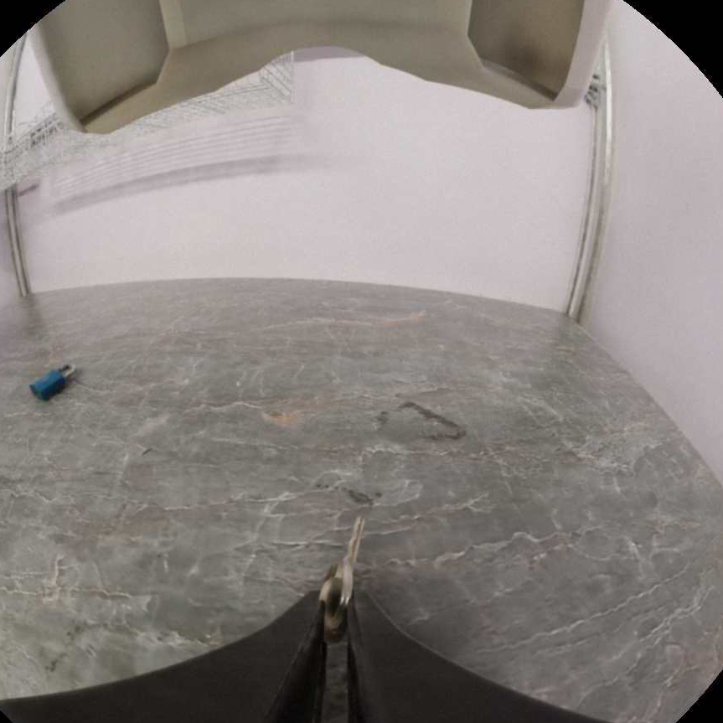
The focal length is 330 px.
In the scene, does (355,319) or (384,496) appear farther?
(355,319)

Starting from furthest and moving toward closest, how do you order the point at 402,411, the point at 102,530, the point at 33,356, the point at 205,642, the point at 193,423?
the point at 33,356
the point at 402,411
the point at 193,423
the point at 102,530
the point at 205,642

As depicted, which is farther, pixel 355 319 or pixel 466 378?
pixel 355 319

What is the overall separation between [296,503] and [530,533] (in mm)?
100

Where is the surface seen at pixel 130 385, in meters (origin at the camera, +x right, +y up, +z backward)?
(-0.159, -0.014, -0.186)

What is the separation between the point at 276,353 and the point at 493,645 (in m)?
0.222

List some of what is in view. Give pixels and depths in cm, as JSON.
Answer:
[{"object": "metal key", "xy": [335, 606], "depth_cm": 6.2}, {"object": "long white wire basket", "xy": [269, 86], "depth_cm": 26.6}, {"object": "small blue padlock", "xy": [54, 377], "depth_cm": 16.8}]

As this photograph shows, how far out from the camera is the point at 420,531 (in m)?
0.114

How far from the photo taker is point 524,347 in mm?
284

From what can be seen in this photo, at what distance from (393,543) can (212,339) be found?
0.720ft

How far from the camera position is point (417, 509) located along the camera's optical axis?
12.3 cm

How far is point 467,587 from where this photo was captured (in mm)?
91

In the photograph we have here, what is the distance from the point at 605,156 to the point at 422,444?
20.06 inches

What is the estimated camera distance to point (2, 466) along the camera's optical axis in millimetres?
99

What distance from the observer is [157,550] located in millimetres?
91

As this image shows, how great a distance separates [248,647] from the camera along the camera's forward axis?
0.099 feet

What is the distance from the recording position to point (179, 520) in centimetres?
10.5

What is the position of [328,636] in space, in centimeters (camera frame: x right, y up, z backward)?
(-0.7, -6.2, -5.5)
